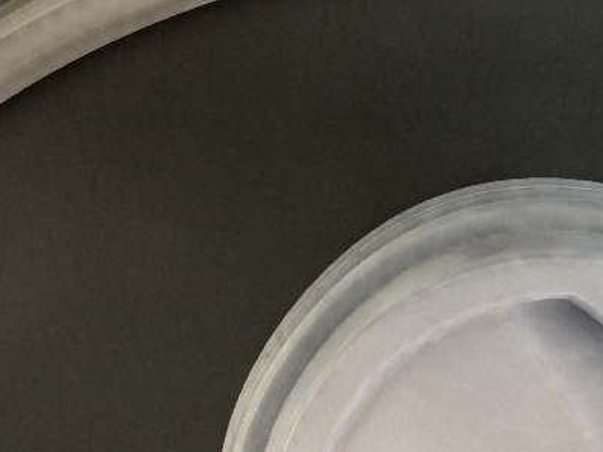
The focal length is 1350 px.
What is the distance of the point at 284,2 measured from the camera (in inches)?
11.59

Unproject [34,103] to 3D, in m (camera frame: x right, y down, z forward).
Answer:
(-0.058, -0.026, 0.300)

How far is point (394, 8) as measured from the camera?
11.58 inches

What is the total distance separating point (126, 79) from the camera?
298 millimetres

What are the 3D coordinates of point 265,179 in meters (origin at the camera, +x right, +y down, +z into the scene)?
(-0.008, -0.010, 0.301)

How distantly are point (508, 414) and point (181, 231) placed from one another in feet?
0.460

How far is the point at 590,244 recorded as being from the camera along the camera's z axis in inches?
7.05

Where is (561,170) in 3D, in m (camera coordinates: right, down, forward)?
(0.058, -0.012, 0.299)

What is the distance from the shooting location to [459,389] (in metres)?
0.176

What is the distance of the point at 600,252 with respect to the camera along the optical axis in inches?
6.92

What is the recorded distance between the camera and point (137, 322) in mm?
307

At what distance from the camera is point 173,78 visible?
0.298 metres

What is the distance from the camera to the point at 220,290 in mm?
305
